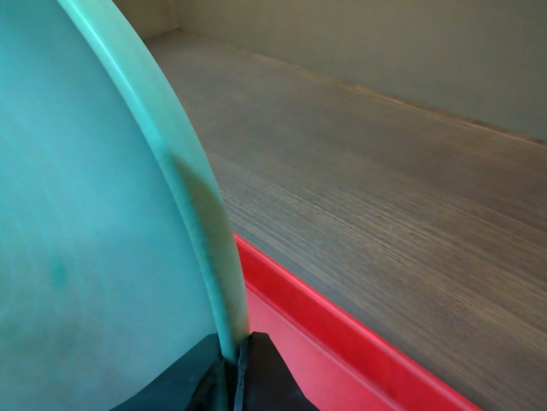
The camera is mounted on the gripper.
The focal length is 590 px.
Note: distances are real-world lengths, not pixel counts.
* **spatial distance the point at [326, 242] to the point at [20, 60]:** 289 mm
* **extra depth of the point at [303, 231] over the point at [78, 341]:** 263 mm
* **the point at [233, 77]/the point at [273, 203] closer to camera:** the point at [273, 203]
* **depth of the point at [326, 242]:** 382 mm
* **estimated depth of the point at [20, 60]:** 110 mm
* **range to the point at [352, 252]:** 369 mm
* **the point at [352, 252] to the point at [303, 231] straight line:** 43 mm
